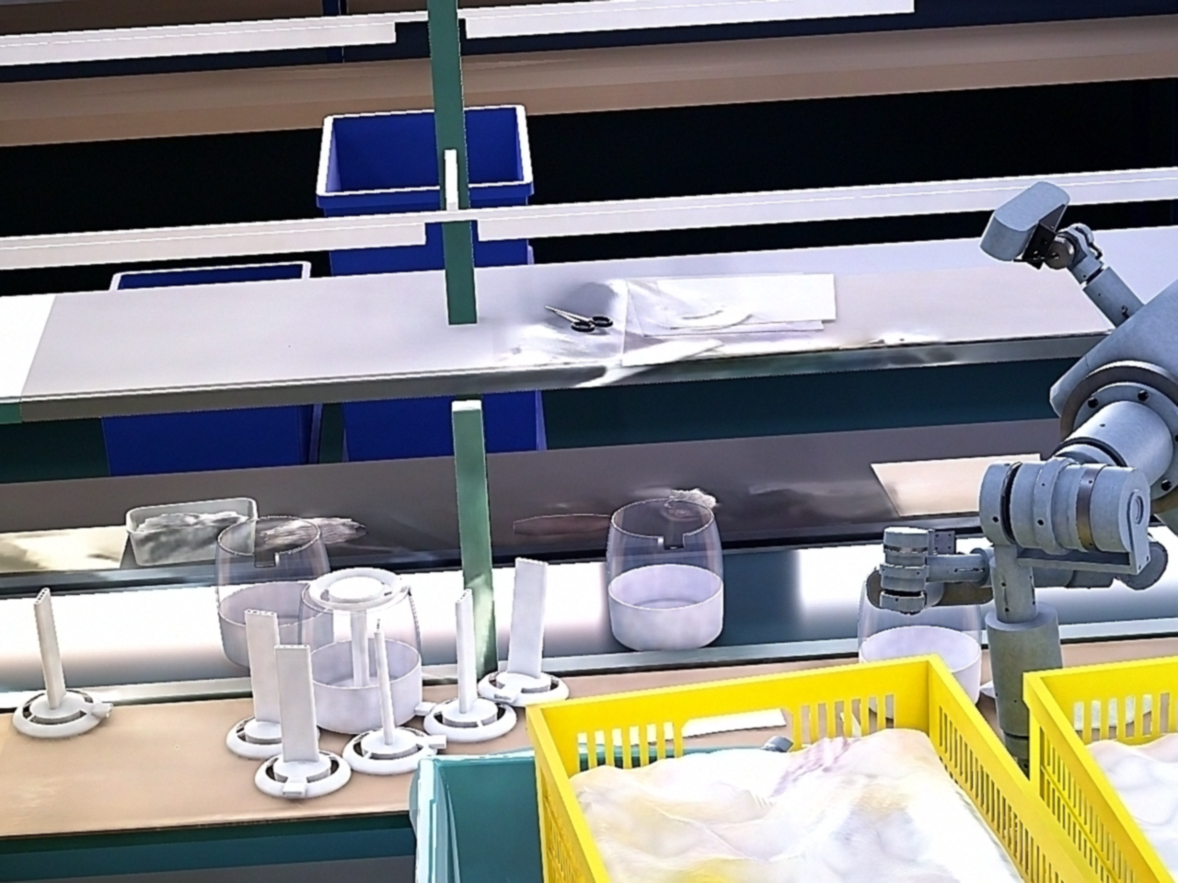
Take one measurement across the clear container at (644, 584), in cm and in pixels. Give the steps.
Physical size ≈ 15.5 cm
Opposite edges: (607, 578), (723, 570)
Apparent size = √((723 - 607)² + (578 - 570)²) = 116 px
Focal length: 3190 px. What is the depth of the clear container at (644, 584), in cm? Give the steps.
Depth = focal length · physical size / apparent size = 3190 · 15.5 / 116 = 426.2 cm
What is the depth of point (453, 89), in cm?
415.8
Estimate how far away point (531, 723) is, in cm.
310.5
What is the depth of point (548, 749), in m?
3.039
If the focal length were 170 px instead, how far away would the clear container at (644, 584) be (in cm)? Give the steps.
Depth = focal length · physical size / apparent size = 170 · 15.5 / 116 = 22.7 cm
